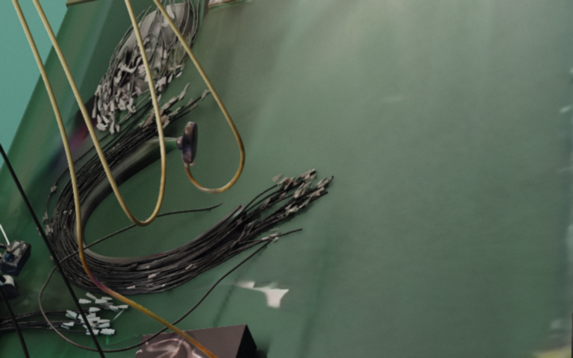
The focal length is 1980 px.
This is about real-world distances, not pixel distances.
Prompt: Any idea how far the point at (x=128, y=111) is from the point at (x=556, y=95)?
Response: roughly 95 cm

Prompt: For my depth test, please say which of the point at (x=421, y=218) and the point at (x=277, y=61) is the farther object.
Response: Probably the point at (x=277, y=61).

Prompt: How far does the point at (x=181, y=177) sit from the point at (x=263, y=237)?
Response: Straight line: 32 cm.

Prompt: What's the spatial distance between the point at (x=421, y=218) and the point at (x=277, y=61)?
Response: Best guess: 72 cm.

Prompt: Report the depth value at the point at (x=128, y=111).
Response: Maybe 414 cm.

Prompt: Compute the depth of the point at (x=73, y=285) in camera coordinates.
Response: Its depth is about 371 cm.

